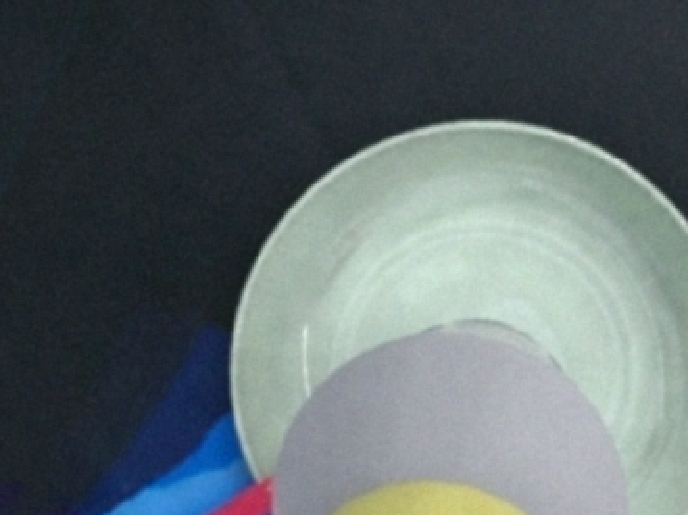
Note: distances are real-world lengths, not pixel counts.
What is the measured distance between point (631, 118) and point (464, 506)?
0.860ft

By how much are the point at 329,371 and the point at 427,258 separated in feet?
0.21

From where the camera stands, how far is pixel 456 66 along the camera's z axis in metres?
0.30

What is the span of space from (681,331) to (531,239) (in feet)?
0.24

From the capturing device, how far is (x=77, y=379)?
335 mm

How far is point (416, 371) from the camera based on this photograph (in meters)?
0.10

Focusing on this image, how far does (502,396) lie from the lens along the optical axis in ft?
0.32

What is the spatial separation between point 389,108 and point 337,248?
0.210 feet

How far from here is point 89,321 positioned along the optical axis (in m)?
0.33

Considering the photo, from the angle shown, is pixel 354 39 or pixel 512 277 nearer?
pixel 512 277

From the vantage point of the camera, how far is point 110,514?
1.081 ft

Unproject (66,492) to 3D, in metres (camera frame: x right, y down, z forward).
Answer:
(-0.144, 0.111, 0.335)

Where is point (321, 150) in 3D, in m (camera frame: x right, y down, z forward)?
(-0.010, -0.046, 0.312)

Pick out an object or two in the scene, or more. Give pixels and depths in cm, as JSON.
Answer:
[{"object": "red clamp", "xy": [256, 506], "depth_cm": 26.6}]

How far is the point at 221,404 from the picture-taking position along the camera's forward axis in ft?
1.04

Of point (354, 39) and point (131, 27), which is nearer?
point (354, 39)

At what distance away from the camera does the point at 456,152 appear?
11.03 inches

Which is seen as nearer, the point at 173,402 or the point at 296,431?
the point at 296,431
